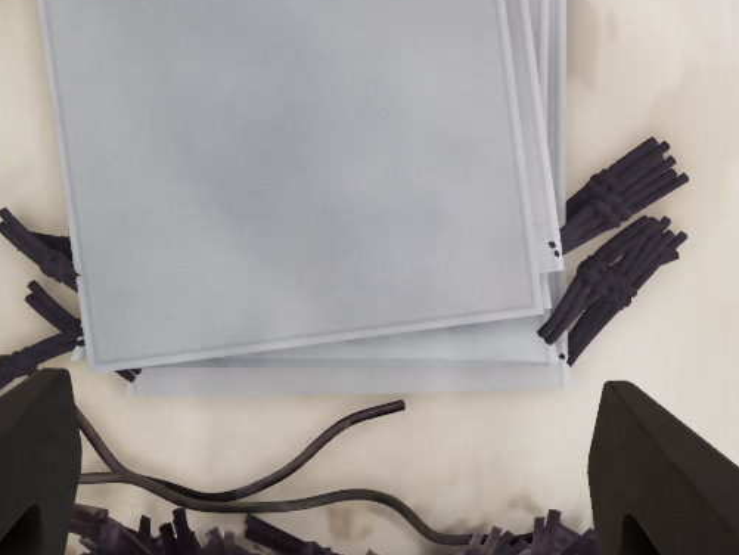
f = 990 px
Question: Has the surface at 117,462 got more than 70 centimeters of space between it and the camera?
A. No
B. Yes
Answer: A

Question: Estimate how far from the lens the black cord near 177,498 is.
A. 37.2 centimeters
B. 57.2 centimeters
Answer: A

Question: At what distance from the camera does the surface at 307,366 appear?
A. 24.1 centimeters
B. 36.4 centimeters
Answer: B

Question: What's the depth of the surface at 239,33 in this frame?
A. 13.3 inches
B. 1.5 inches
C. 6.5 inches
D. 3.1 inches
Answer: A

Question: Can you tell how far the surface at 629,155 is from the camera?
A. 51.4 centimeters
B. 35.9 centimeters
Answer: B

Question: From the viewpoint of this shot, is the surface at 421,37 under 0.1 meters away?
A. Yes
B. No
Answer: B

